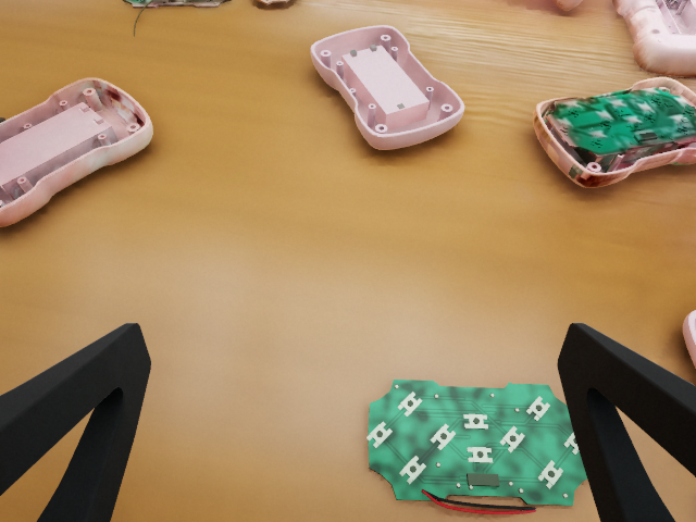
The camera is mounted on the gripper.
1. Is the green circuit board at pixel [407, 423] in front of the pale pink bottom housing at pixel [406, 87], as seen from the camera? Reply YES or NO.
YES.
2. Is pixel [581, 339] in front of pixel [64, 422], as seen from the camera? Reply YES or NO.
NO.
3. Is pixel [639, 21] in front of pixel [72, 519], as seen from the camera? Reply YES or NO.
NO.
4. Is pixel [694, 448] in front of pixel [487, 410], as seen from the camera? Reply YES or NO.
YES.
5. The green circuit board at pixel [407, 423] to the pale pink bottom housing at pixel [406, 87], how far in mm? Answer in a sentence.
A straight line from the green circuit board at pixel [407, 423] to the pale pink bottom housing at pixel [406, 87] would be 168 mm long.
